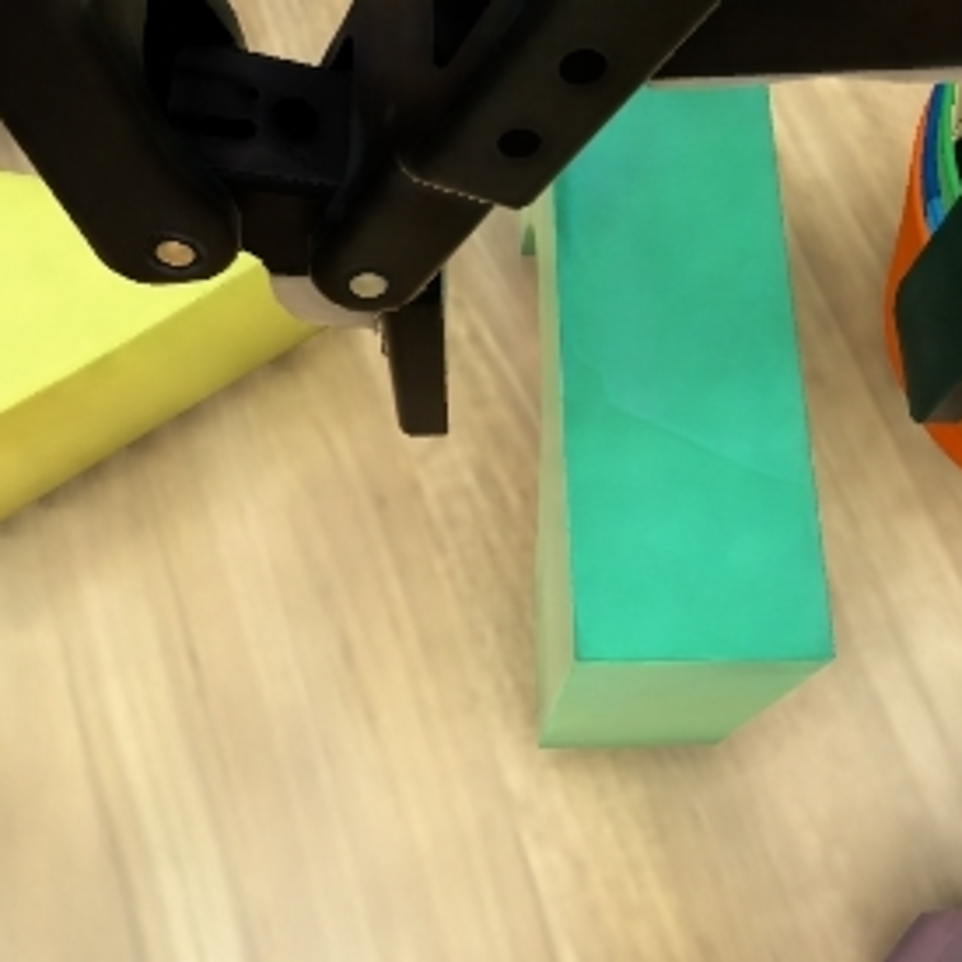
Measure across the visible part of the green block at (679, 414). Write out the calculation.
Real span: about 4.3 cm
Edges: (542, 420), (803, 410)
Span in pixels = sqrt((803 - 542)^2 + (420 - 410)^2) = 261 px
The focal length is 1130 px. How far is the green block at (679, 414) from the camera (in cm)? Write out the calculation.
Distance = focal length * real span / span in pixels = 1130 * 4.3 / 261 = 18.6 cm
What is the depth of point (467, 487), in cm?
24.7
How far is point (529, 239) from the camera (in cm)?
25.7
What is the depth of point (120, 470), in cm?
24.9
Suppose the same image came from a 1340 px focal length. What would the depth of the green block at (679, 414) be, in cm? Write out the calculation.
Distance = focal length * real span / span in pixels = 1340 * 4.3 / 261 = 22.1 cm
